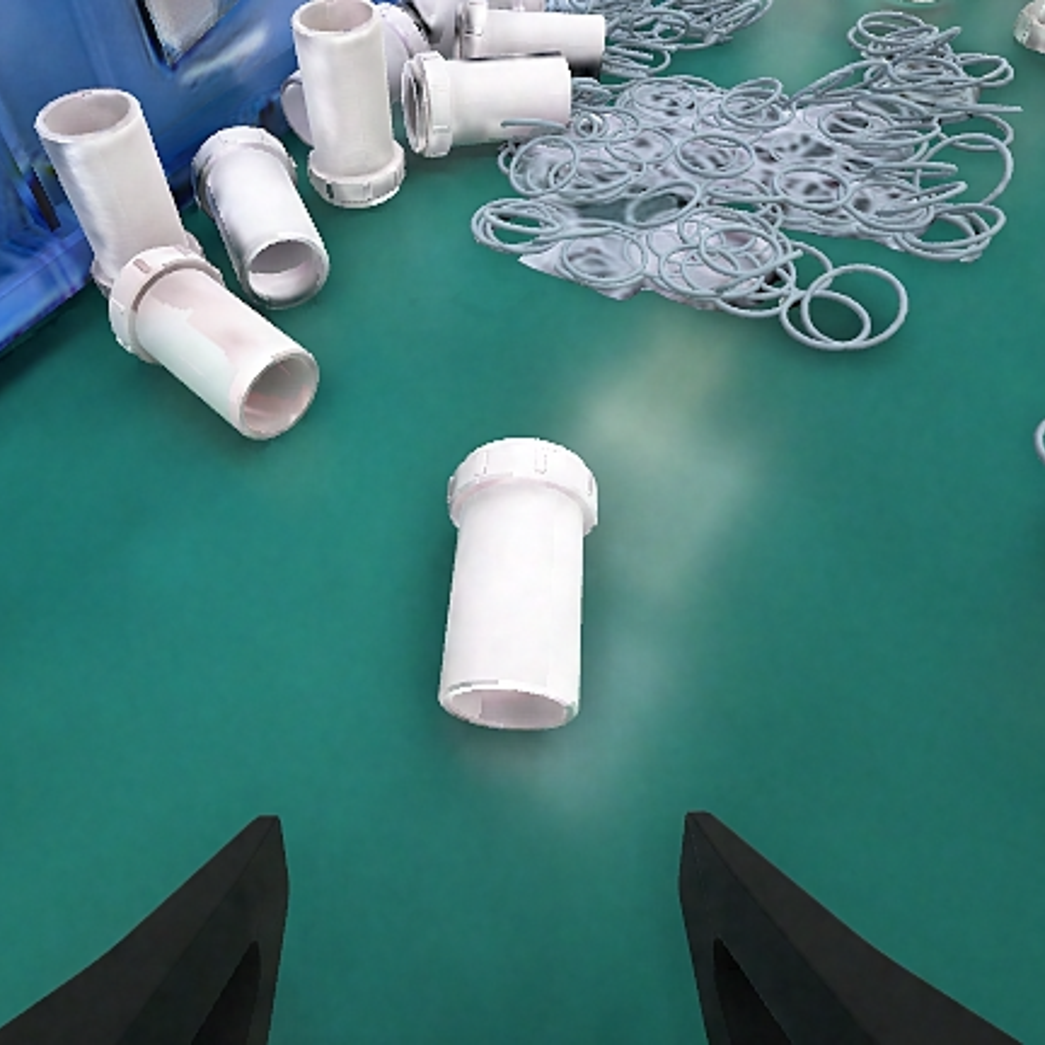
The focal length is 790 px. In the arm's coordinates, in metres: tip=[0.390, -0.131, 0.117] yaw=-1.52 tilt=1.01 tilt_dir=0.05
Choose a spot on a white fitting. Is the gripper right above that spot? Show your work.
White fitting: pixel (526, 557)
Where the gripper would land: (483, 897)
Error right in the picture ≈ 0.009 m
Error up in the picture ≈ 0.051 m
Picture right, in the arm's axes = (cos(yaw), sin(yaw)) = (cos(-1.52), sin(-1.52)) = (0.051, -0.999)
Picture up, in the arm's axes = (-sin(yaw), cos(yaw)) = (0.999, 0.051)
Move = error right × picture right + error up × picture up = 0.009 × (0.051, -0.999) + 0.051 × (0.999, 0.051) = (0.051, -0.006) m
Goal = tip + move = (0.390, -0.131) + (0.051, -0.006) = (0.441, -0.137) m
Length of the move = √(0.051² + (-0.006)²) = 0.051 m
Lined up (within 0.02 m)? 0.051 ≥ 0.02, so no
